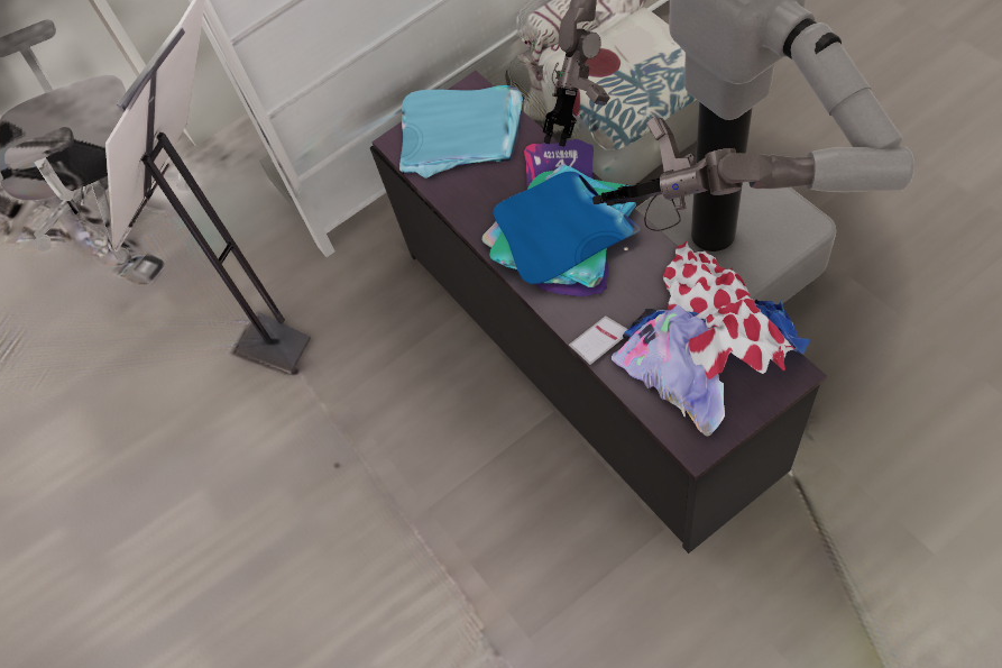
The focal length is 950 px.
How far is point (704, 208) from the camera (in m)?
2.679
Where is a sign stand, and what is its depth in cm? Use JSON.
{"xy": [144, 139], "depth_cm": 241.4}
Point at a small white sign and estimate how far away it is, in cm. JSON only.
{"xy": [609, 330], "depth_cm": 238.3}
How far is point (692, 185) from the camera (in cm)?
193.4
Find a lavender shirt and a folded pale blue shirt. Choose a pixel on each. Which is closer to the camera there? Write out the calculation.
Lavender shirt: pixel (662, 345), depth ≈ 226.4 cm
Folded pale blue shirt: pixel (478, 120), depth ≈ 279.4 cm
Depths: 226.4 < 279.4
Answer: lavender shirt
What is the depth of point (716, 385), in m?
2.187
